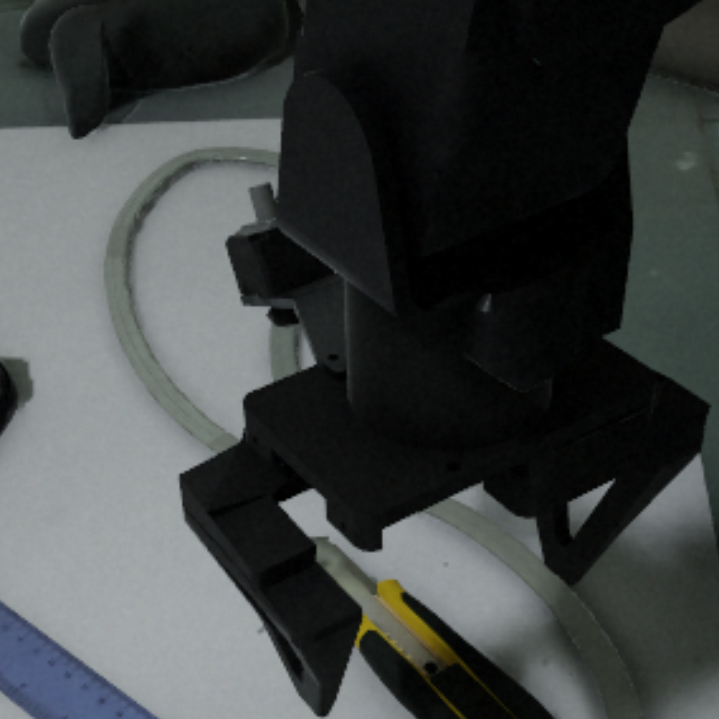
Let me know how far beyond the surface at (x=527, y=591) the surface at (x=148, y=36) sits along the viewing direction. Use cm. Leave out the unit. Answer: 37.9
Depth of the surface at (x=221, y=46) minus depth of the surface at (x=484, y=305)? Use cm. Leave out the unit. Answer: 59.0
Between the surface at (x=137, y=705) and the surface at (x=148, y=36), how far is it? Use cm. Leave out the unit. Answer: 54.7
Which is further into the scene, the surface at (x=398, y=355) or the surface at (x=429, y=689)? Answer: surface at (x=429, y=689)
